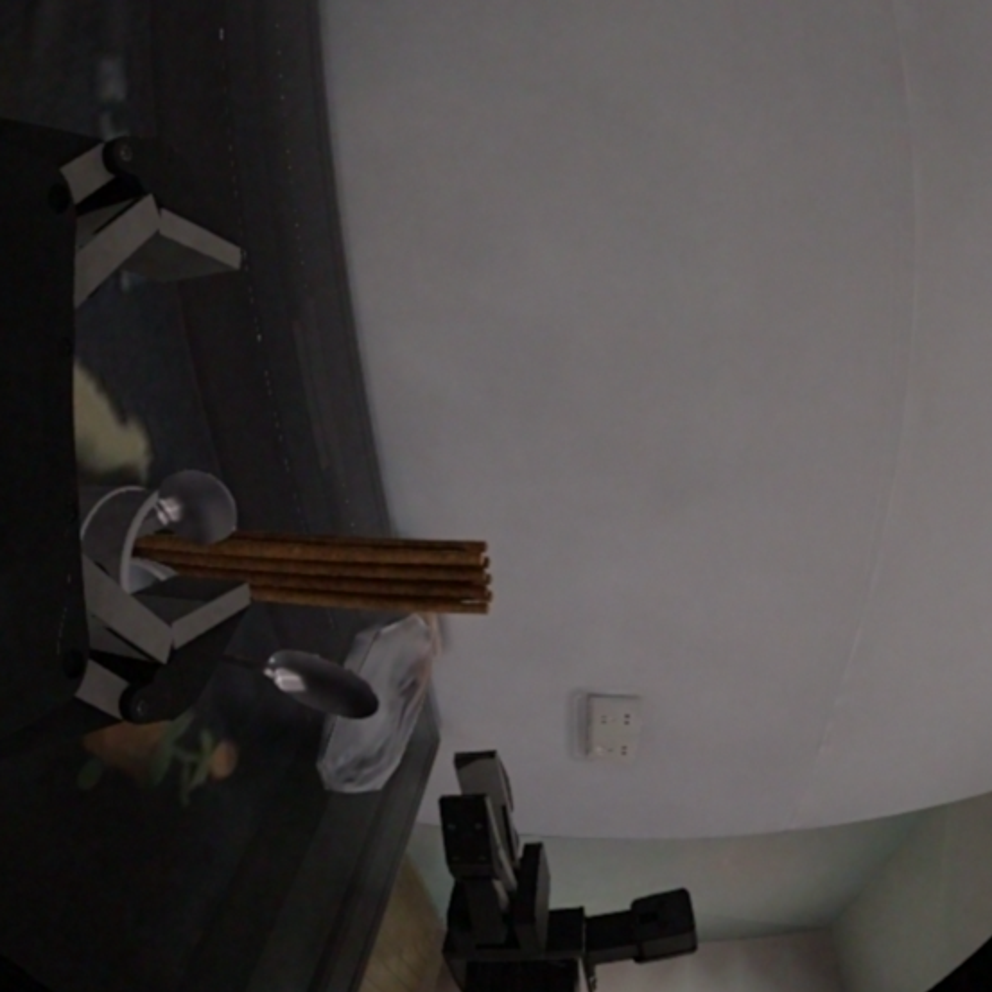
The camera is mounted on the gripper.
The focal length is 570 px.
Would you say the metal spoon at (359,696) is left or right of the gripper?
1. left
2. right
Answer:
2.
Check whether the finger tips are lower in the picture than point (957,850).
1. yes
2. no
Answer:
2.
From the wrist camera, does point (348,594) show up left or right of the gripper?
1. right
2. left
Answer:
1.
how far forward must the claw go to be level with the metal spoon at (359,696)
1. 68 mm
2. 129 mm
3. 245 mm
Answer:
1.
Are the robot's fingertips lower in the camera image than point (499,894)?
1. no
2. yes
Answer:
1.
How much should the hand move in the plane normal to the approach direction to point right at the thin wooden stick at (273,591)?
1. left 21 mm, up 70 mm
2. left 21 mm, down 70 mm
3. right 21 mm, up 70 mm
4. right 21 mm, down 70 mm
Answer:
2.
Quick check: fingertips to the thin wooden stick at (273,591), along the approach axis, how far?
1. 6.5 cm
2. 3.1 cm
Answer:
1.
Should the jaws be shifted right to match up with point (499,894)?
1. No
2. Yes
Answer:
2.
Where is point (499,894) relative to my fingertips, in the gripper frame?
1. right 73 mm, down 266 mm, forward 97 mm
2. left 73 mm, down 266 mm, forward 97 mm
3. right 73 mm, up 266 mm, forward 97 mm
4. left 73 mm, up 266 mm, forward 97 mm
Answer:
1.
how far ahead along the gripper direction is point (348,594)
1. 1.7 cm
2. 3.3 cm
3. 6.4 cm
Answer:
3.
